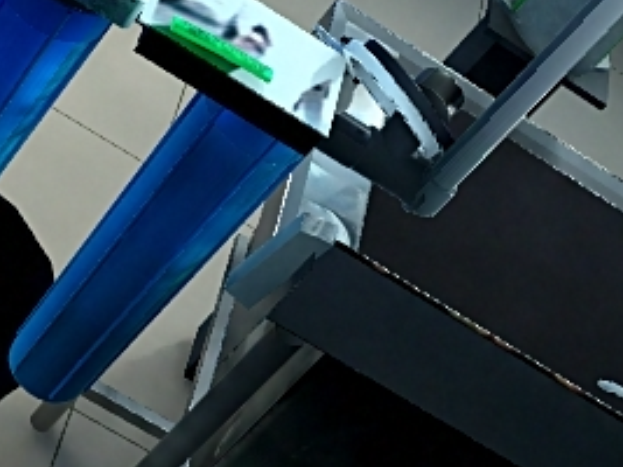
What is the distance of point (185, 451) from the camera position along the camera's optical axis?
1974 millimetres

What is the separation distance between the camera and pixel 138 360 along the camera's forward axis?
297.3 cm

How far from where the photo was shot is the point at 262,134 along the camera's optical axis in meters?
1.65

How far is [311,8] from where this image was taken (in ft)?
12.81

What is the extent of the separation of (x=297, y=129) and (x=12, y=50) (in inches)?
10.78

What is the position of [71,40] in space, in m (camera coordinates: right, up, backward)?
(-0.219, 0.176, -1.619)

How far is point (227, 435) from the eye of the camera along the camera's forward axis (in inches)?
80.46

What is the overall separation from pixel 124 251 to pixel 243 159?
0.19 m

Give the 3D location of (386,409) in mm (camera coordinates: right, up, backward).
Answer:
(81, -190, -1921)

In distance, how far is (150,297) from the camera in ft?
6.00

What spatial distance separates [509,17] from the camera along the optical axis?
7.997ft

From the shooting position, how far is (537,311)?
2.47 metres

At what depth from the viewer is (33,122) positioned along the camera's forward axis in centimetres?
172.9

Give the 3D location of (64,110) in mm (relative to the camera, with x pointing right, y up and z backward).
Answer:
(-453, 225, -3247)
